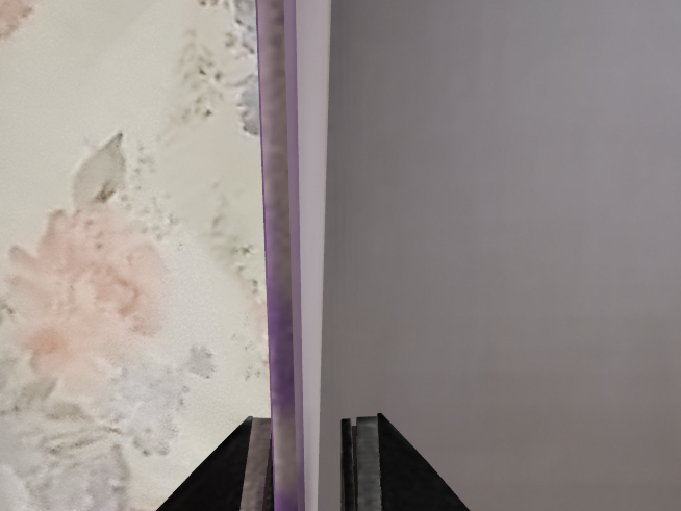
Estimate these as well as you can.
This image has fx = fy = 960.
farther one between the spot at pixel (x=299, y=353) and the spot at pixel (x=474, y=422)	spot at pixel (x=474, y=422)
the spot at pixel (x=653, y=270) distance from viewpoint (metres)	0.214
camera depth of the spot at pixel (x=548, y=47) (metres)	0.199
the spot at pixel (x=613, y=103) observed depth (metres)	0.202
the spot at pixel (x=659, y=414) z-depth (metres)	0.226
